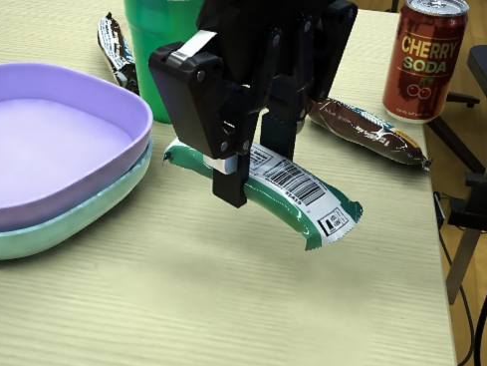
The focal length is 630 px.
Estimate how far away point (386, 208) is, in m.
0.476
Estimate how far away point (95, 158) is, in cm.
46.5
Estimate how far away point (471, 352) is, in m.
1.295
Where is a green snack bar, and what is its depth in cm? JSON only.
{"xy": [331, 222], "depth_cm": 34.8}
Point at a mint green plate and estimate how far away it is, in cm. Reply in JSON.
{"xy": [34, 245], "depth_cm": 39.7}
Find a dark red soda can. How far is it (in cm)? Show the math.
Position in the image: (409, 92)
Edge pixels: (391, 52), (454, 65)
Size in pixels = √((454 − 391)² + (65 − 52)²) = 64 px
True size ≈ 5.6 cm
Distance = focal length × true size / size in pixels = 630 × 5.6 / 64 = 55.1 cm
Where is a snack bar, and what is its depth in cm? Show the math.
Position in the image: (356, 131)
Edge pixels: (365, 146), (378, 117)
Size in pixels = √((378 − 365)² + (146 − 117)²) = 32 px
True size ≈ 2.8 cm
Distance = focal length × true size / size in pixels = 630 × 2.8 / 32 = 55.1 cm
